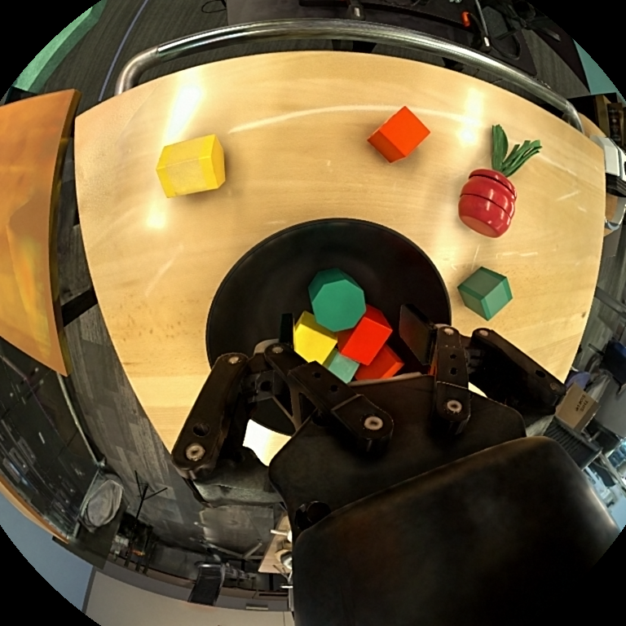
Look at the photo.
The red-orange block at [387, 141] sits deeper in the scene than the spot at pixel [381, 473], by 9cm.
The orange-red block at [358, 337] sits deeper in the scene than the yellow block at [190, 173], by 5cm.
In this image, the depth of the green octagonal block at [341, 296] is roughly 18cm.
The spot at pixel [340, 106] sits 16cm from the camera.
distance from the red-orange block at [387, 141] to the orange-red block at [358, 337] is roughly 15cm
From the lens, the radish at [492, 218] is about 16cm away.
